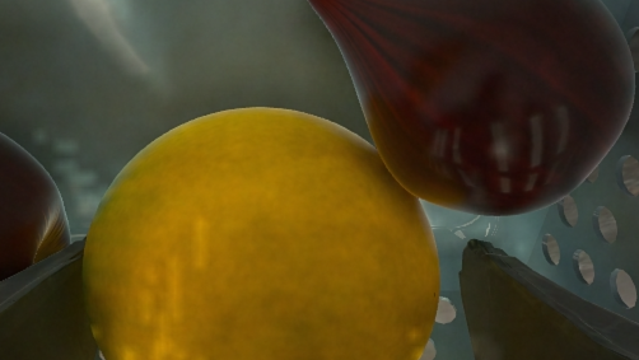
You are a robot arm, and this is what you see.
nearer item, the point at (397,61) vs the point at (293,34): The point at (397,61).
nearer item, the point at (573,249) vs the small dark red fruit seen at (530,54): The small dark red fruit seen at (530,54).
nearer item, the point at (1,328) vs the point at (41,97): The point at (1,328).
